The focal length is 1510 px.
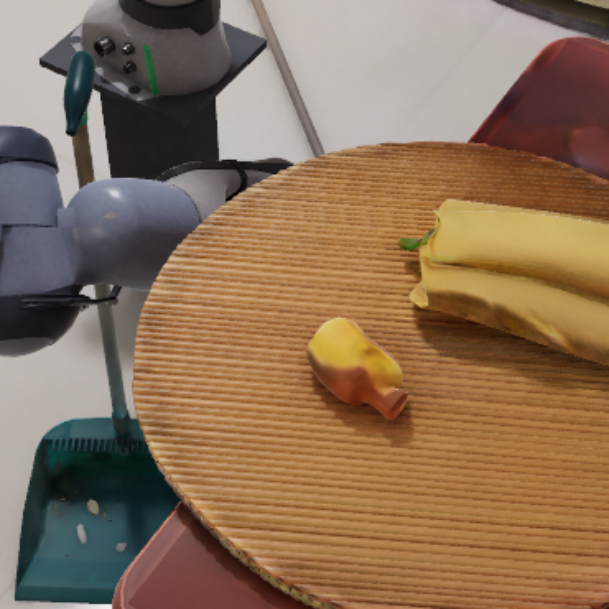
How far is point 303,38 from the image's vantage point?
262.4cm

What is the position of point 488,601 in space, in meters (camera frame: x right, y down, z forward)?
(0.129, 0.208, 1.061)

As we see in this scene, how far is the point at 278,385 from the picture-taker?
3.872 ft

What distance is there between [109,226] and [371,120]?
114.7cm

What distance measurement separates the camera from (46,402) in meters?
2.103

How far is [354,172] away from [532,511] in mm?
374

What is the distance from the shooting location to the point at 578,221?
4.012ft

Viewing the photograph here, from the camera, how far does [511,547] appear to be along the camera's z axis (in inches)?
42.91

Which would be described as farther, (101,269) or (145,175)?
(145,175)

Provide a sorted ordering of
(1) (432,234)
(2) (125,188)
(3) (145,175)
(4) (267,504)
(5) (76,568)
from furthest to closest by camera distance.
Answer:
(3) (145,175), (5) (76,568), (2) (125,188), (1) (432,234), (4) (267,504)

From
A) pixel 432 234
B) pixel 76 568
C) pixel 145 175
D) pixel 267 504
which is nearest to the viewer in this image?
pixel 267 504

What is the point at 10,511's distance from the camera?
6.523 ft

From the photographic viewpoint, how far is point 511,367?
119.6 centimetres

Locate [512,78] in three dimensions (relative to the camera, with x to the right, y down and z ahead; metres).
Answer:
(0.357, -0.388, 2.557)

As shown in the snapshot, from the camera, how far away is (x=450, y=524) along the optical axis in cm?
110.1

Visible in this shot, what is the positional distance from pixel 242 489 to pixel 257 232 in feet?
0.861

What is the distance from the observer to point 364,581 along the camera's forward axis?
3.512 feet

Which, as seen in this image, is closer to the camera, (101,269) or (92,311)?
(101,269)

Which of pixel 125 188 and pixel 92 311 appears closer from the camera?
pixel 125 188

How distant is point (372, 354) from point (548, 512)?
0.583ft

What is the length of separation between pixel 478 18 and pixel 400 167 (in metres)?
1.394

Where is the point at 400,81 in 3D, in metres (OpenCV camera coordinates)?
(0.164, -0.380, 2.550)

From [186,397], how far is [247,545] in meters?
0.141
